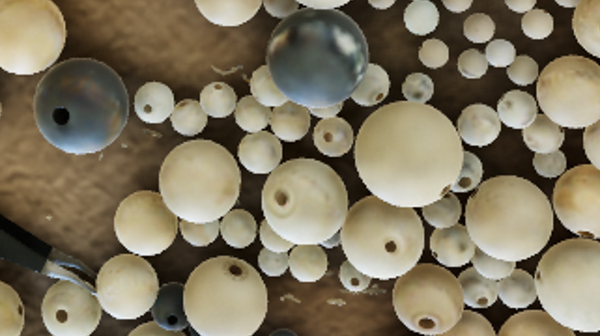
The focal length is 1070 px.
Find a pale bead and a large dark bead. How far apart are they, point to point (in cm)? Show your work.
Pale bead: pixel (395, 165), depth ≈ 28.9 cm
Large dark bead: pixel (79, 109), depth ≈ 30.0 cm
Difference in the image plane ≈ 8.8 cm
Depth difference = 30.0 - 28.9 = 1.1 cm
Straight-line distance = sqrt(difference in the image plane^2 + depth difference^2) = sqrt(8.8^2 + 1.1^2) = 8.9 cm
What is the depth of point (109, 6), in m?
0.318
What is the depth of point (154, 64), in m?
0.322
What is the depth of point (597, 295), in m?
0.296
